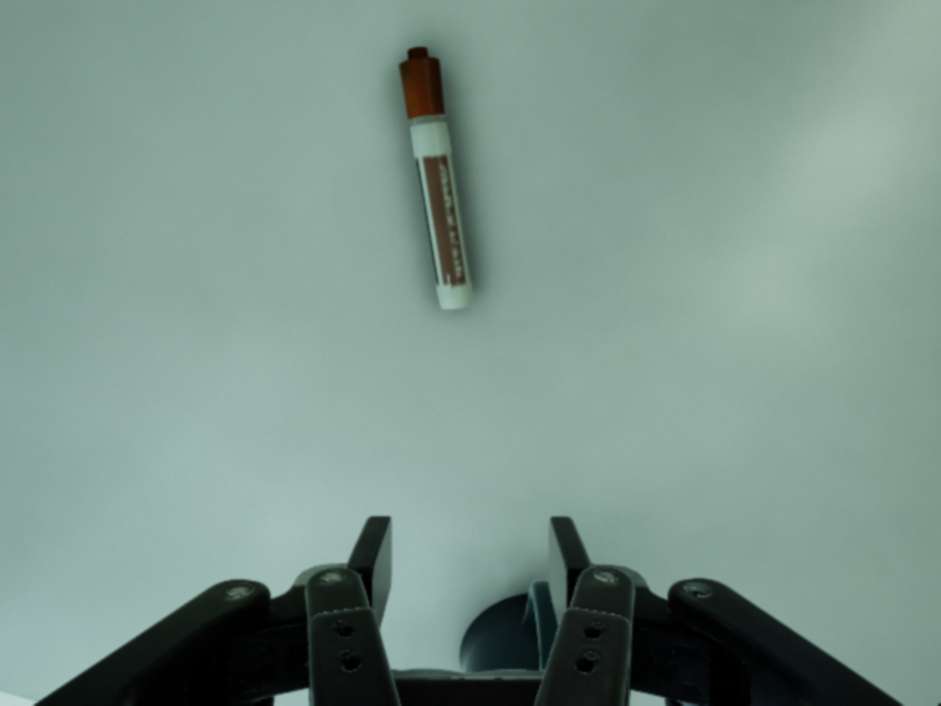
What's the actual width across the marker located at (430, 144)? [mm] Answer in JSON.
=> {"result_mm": 17}
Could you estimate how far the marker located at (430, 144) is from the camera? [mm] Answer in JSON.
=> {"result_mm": 264}
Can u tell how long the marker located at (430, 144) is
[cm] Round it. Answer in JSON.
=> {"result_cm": 9}
